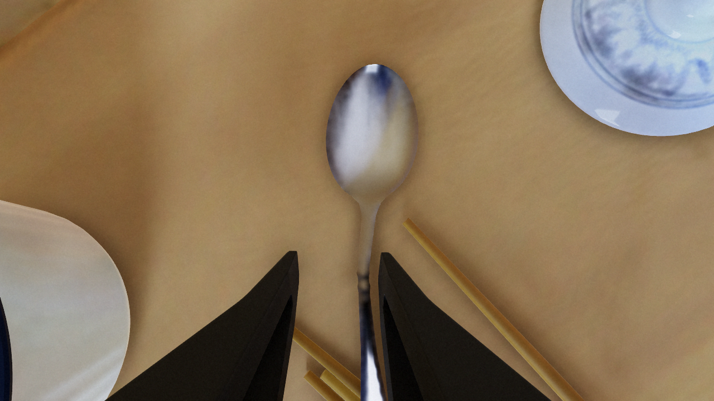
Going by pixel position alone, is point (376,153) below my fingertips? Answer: No.
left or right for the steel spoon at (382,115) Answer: Right, judging by the image.
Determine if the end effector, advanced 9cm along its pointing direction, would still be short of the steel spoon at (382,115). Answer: no
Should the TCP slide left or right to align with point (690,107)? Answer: It's right for point (690,107).
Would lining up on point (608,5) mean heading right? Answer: yes
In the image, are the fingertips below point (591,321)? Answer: No.
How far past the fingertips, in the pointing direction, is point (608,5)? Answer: Around 5.0cm to go.
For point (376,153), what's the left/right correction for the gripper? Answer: Roughly 1.6cm right for point (376,153).
